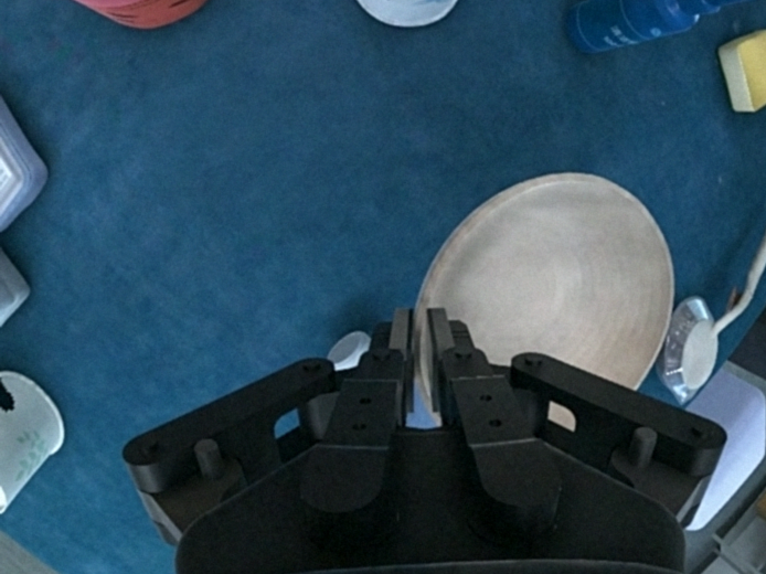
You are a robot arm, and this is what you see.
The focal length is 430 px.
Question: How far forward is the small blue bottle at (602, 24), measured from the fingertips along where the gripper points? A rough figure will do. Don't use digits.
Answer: thirteen centimetres

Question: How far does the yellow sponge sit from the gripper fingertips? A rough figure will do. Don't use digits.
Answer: forty-three centimetres

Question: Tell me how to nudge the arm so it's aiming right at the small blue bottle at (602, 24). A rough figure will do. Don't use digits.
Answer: twelve centimetres to the right / sixteen centimetres up

